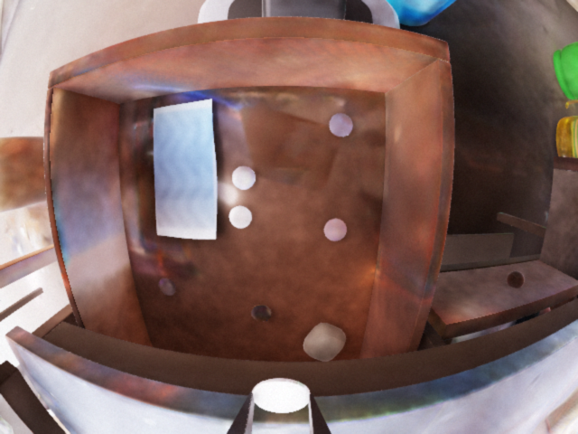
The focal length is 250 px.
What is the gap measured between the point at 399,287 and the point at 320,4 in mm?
391

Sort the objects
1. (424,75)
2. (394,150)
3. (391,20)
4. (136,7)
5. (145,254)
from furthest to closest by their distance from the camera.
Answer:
(136,7) → (391,20) → (145,254) → (394,150) → (424,75)

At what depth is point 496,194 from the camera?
2.594 ft

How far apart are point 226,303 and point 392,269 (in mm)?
196

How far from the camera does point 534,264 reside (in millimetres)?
299

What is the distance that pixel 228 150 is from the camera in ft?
0.827

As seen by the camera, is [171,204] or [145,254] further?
[145,254]

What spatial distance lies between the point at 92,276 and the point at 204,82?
23.1cm

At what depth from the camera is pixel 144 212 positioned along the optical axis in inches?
10.47

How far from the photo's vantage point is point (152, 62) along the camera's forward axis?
5.80 inches

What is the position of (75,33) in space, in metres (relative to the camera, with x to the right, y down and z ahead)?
(-0.955, -0.817, 0.620)

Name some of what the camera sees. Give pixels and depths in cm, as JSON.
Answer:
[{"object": "pale blue rectangular sheet", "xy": [186, 155], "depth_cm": 24.2}]

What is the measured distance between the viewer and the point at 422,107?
16.5 centimetres

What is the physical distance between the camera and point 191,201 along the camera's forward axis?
0.252 m

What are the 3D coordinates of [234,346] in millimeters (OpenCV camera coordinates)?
(-74, 176, 306)

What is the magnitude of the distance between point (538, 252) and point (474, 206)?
0.631 meters

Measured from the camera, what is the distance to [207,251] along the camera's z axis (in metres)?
0.276

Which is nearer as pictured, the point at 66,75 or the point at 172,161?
the point at 66,75
